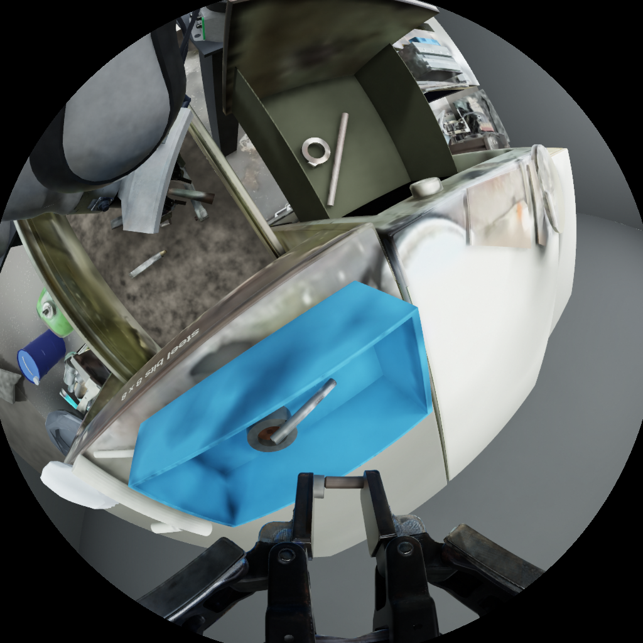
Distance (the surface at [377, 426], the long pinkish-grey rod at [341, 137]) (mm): 559
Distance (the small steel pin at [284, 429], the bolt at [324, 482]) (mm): 44
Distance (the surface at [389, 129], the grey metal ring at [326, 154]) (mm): 216
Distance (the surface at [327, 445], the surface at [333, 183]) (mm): 500
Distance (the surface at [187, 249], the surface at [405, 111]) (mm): 587
